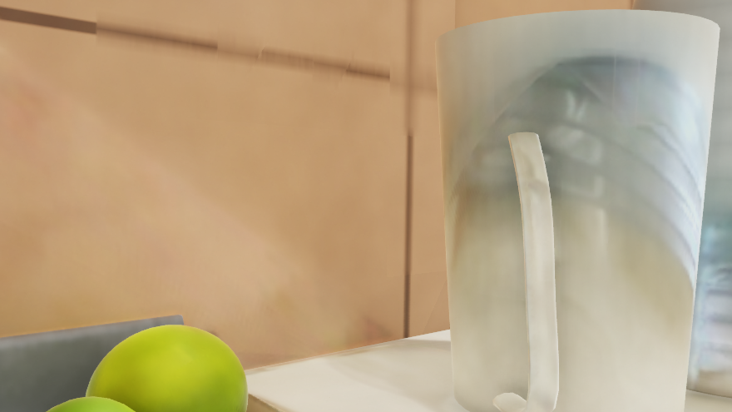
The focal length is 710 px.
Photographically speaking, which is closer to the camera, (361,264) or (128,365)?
(128,365)

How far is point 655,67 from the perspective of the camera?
0.970 feet

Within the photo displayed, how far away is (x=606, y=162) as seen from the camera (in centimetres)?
29.7

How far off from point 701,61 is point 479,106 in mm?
92

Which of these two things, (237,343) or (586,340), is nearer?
(586,340)

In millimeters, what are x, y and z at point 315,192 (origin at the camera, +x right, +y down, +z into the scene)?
(-31, -8, 432)

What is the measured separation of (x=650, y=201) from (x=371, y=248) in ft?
0.671

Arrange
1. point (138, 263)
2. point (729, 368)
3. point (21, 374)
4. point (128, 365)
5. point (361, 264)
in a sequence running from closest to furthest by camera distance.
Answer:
1. point (128, 365)
2. point (21, 374)
3. point (138, 263)
4. point (729, 368)
5. point (361, 264)

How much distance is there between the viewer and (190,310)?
371 mm

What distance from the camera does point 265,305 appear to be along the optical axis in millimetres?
408

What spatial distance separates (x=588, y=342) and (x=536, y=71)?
114 mm

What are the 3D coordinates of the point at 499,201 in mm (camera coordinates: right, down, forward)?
(57, -2, 314)

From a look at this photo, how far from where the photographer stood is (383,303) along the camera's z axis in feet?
1.573

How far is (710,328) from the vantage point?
380 millimetres

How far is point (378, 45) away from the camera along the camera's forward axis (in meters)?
0.466

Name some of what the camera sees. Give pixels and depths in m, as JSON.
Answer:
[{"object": "container", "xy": [572, 357], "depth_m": 0.306}]

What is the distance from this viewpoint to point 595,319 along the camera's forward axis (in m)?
0.303

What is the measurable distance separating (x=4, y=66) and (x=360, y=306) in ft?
0.853
